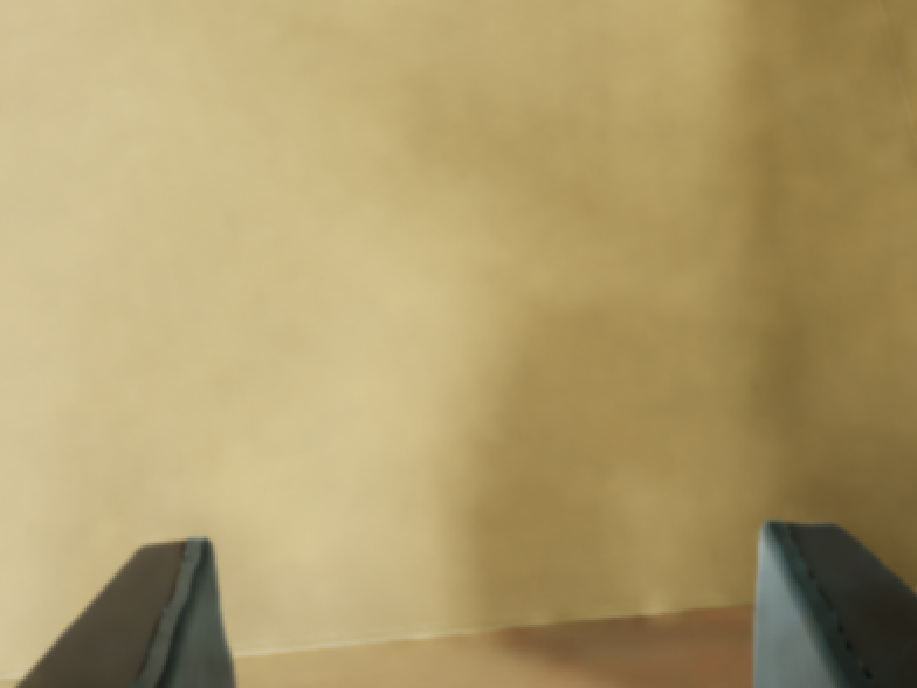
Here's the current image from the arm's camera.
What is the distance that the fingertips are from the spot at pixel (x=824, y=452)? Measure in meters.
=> around 0.052 m
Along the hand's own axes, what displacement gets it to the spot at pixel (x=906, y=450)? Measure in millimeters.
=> 36 mm to the right, 19 mm down, 39 mm forward
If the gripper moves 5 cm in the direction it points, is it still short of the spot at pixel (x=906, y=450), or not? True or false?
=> false
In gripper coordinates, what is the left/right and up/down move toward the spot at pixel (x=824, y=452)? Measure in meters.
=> 0.029 m to the right, 0.019 m down
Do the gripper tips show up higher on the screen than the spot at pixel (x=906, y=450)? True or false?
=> false
